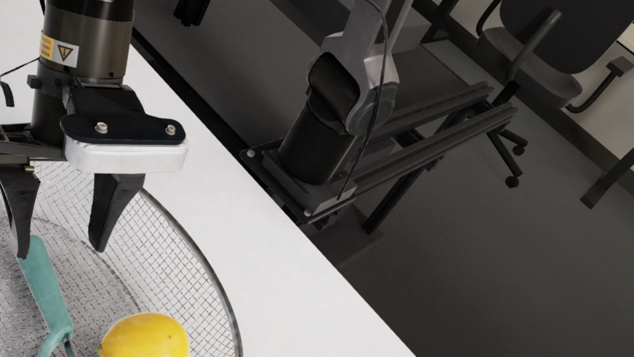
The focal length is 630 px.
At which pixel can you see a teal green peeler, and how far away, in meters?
(53, 309), 0.483 meters

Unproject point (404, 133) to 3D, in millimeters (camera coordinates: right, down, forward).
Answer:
(157, -81, 1120)

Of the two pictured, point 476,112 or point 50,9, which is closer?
point 50,9

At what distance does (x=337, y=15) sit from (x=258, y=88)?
0.37 meters

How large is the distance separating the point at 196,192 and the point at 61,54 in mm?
308

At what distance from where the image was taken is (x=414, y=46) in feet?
4.58

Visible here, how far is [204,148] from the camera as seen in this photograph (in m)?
0.76

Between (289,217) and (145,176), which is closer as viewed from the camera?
(145,176)

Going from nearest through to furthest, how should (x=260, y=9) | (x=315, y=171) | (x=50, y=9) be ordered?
(x=50, y=9) → (x=315, y=171) → (x=260, y=9)

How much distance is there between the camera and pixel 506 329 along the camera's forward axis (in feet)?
6.86

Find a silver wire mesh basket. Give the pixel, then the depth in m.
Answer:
(164, 212), 0.560 m

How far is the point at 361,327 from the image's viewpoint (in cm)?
67.6

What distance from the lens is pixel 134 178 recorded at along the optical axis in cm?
46.7

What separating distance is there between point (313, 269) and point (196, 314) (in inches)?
6.45

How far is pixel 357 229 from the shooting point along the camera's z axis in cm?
166.0

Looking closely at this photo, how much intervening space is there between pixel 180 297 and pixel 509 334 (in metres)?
1.72

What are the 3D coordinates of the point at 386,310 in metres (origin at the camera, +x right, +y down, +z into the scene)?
(0.207, 0.391, 1.869)

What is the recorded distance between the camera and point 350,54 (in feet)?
2.16

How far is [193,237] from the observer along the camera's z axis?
651mm
